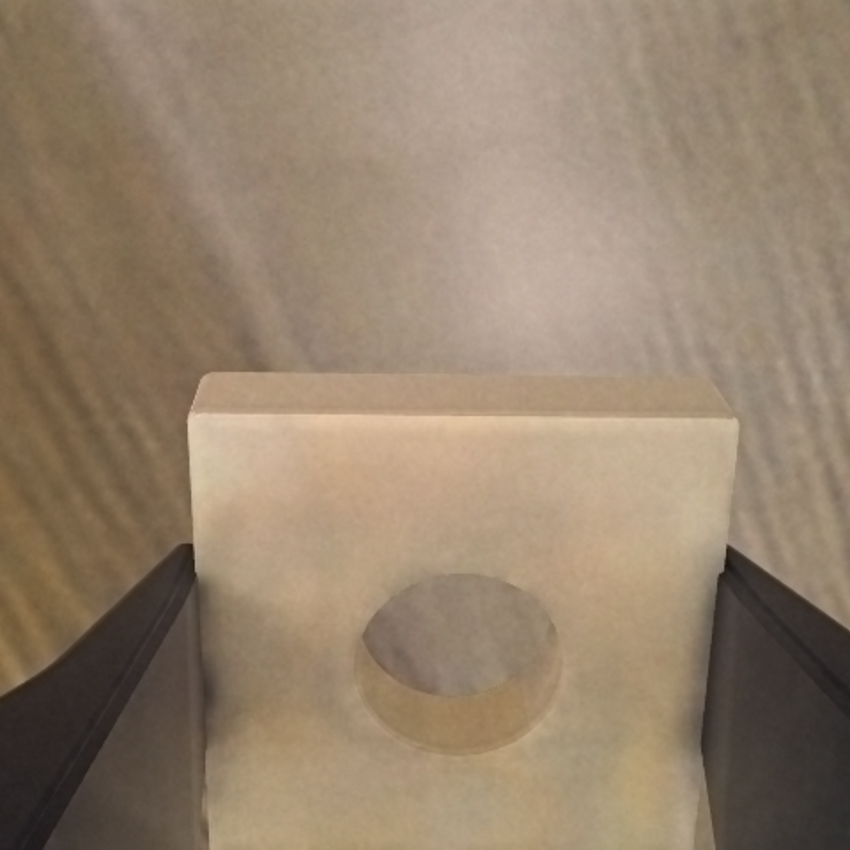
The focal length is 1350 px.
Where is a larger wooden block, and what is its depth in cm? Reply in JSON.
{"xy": [303, 772], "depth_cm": 11.5}
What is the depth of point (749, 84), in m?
0.161
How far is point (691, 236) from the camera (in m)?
0.168
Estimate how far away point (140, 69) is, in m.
0.163
